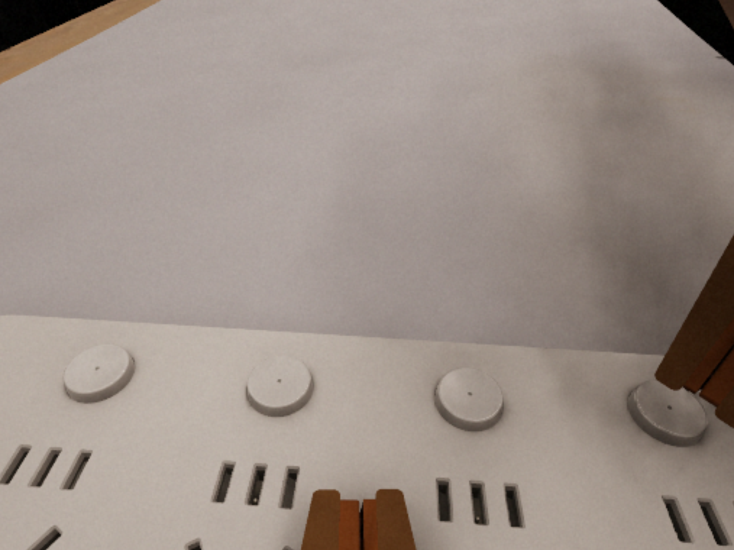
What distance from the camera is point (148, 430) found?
102 mm

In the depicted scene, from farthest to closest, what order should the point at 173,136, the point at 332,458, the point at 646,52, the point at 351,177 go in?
the point at 646,52 > the point at 173,136 > the point at 351,177 > the point at 332,458

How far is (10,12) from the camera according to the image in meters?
1.215

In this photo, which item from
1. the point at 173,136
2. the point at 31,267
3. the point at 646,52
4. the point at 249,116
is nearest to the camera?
the point at 31,267

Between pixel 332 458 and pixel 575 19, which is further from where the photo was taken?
pixel 575 19

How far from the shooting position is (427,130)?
10.90 inches

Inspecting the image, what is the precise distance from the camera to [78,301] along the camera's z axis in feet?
0.561

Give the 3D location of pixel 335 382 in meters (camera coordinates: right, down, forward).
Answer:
(-0.007, 0.024, 0.112)

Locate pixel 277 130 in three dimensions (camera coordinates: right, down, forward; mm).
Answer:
(-51, -81, 273)

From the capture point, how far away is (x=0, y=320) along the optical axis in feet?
0.407

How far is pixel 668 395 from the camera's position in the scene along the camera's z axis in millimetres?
109

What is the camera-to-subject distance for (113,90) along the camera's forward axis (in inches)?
12.31

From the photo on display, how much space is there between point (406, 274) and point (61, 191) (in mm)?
164

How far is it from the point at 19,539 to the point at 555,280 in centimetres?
17.0

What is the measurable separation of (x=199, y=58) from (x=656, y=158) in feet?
1.023

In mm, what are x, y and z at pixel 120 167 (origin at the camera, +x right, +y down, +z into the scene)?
(-122, -54, 240)

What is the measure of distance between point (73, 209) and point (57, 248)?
28 mm

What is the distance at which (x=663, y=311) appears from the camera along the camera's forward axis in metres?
0.174

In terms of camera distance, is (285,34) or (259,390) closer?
(259,390)

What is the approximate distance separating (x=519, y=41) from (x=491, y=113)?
0.152 metres

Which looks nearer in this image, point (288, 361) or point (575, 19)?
point (288, 361)

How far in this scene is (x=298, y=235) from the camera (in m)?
0.202
